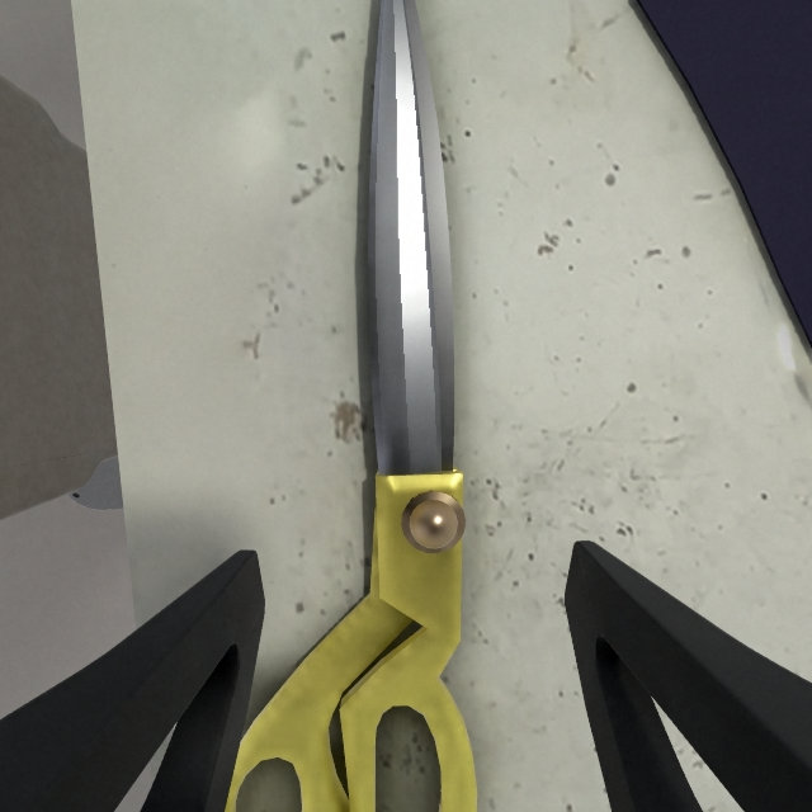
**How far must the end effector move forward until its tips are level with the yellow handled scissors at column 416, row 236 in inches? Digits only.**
2.7

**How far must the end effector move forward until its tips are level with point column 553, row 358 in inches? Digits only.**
2.7

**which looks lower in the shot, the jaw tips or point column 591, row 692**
point column 591, row 692

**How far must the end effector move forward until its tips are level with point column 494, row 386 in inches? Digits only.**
2.5

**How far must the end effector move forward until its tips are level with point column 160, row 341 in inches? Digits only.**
2.8

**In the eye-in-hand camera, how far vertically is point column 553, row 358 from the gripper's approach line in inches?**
0.5 up

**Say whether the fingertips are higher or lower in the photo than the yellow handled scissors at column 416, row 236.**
lower

